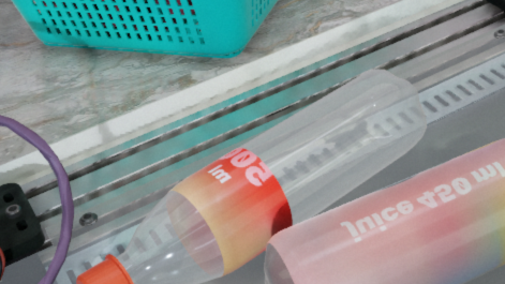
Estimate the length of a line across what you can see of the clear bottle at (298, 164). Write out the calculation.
Real size ≈ 21.2 cm
Edge pixels: (130, 277), (415, 87)
Apparent size = √((415 - 130)² + (277 - 87)²) = 343 px
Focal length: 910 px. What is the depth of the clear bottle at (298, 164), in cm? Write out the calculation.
Depth = focal length × real size / apparent size = 910 × 21.2 / 343 = 56.2 cm
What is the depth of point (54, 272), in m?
0.539
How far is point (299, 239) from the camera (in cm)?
47.4
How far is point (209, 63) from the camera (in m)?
0.762
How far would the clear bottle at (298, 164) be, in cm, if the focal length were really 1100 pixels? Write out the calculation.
Depth = focal length × real size / apparent size = 1100 × 21.2 / 343 = 68.0 cm
